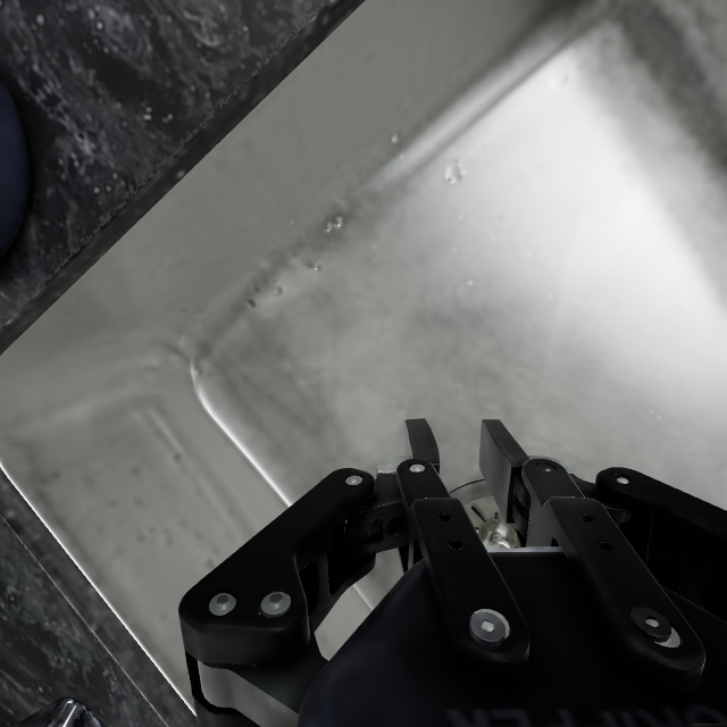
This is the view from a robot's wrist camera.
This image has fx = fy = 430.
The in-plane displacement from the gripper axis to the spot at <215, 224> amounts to 105 mm left and 85 mm up.
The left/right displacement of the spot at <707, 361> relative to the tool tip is 171 mm right.
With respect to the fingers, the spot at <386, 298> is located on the left.
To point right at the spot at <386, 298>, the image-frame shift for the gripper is up.
